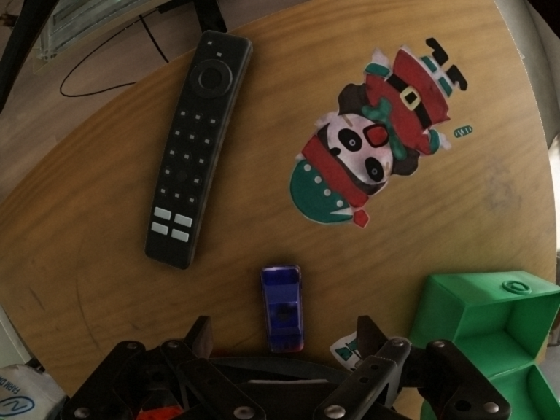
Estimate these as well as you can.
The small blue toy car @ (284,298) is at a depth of 17.0cm.
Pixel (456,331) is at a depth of 13.9cm.
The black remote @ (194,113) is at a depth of 14.7cm.
